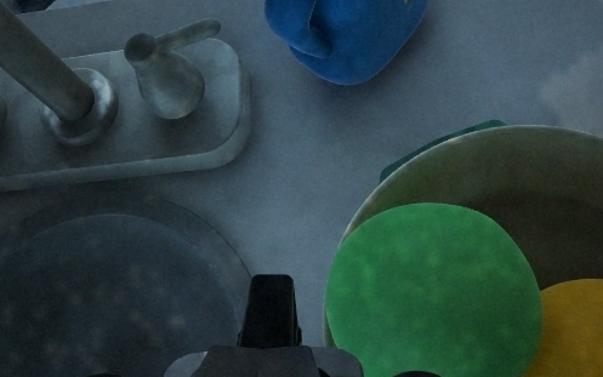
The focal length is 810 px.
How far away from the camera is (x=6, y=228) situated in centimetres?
39.2

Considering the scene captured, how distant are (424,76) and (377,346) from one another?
0.18m

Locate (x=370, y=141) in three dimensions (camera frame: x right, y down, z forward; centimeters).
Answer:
(3.1, -2.1, 36.4)

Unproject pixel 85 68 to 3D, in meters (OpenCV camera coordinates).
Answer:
(-0.102, -0.057, 0.383)

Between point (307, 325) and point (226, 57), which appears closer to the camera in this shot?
point (307, 325)

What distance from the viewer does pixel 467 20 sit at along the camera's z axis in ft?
1.22

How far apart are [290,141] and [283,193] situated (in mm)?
25

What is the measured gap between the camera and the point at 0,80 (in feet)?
1.32

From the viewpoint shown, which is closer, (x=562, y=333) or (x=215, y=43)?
(x=562, y=333)

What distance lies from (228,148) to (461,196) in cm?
11.5

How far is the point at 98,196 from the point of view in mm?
384

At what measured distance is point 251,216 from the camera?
36.5 cm

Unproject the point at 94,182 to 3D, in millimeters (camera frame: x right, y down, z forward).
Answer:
(-100, -3, 390)

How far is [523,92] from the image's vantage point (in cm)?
35.5

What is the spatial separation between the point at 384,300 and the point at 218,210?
0.17m

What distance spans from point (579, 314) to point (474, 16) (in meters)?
0.18

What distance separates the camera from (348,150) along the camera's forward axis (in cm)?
36.5

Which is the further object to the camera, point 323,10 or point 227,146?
point 227,146

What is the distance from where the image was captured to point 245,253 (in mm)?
360

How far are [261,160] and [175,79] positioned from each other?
0.183 feet

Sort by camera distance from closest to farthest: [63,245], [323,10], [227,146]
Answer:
[323,10], [227,146], [63,245]

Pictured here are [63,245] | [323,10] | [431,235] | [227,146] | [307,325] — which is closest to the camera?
[431,235]

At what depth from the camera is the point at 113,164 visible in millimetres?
372
